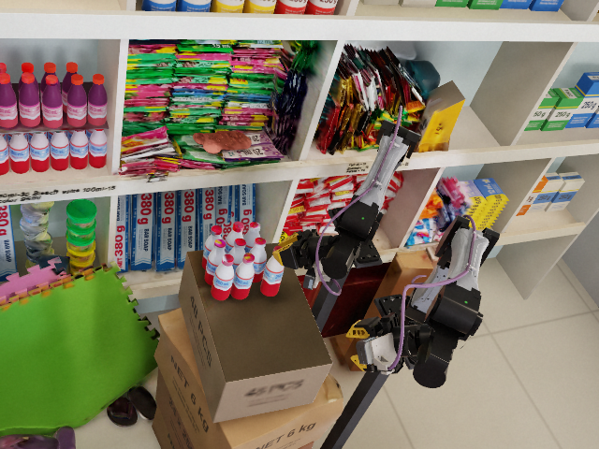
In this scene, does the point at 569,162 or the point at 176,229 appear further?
the point at 569,162

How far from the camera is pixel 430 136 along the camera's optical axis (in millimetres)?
2125

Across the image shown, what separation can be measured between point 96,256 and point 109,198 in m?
0.442

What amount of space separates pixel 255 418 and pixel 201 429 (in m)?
0.176

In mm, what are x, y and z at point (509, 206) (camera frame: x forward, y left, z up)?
(2670, -829, 72)

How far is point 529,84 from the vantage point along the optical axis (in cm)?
218.0

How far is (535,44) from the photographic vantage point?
2.137m

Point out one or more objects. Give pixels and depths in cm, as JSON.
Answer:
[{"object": "bleach bottle", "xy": [273, 280], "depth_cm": 163.7}, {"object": "carton", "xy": [282, 345], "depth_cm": 161.4}]

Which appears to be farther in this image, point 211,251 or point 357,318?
point 357,318

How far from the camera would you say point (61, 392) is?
2.217 meters

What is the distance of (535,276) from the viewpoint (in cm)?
320.7

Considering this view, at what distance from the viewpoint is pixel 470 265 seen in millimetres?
1235

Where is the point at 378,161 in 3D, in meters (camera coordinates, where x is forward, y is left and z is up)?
(1.516, -0.177, 0.142)

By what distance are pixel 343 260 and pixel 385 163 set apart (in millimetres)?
245

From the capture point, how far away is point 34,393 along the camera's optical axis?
216.8cm

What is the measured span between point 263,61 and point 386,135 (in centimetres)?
47.0

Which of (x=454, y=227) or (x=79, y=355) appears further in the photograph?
(x=79, y=355)

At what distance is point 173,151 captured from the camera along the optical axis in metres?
1.813
